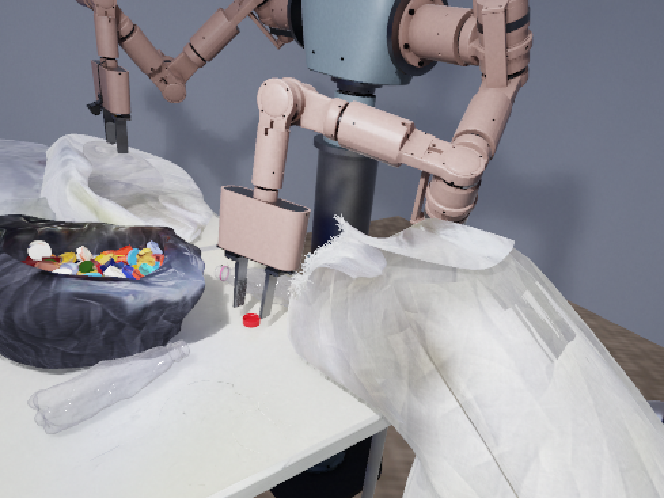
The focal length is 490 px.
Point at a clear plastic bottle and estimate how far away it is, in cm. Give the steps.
Location: (82, 406)
Edge pixels: (100, 360), (119, 400)
Size in the image = sqrt((119 - 100)^2 + (400 - 360)^2) = 44 px
True size ≈ 5.7 cm
Distance = focal length * true size / size in the image = 490 * 5.7 / 44 = 63.5 cm
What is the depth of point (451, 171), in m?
0.672
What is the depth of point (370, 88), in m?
1.150
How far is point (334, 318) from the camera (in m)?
0.663
